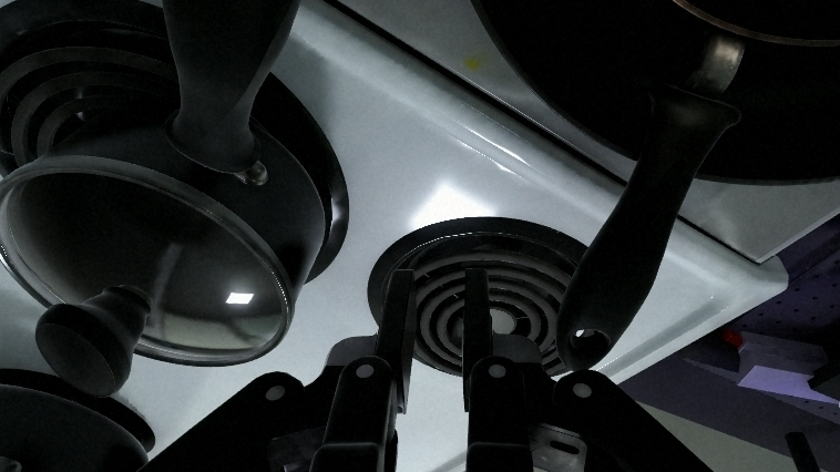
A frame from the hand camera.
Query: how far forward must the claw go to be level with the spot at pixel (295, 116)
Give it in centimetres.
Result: Roughly 13.6 cm
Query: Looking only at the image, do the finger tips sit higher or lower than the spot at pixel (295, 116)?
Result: Lower
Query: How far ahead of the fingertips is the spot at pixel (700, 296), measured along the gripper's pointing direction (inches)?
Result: Roughly 5.6 in
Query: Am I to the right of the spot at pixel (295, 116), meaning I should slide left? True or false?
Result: True
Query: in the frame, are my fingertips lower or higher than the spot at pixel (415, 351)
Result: Higher
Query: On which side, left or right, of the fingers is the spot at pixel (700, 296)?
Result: Right
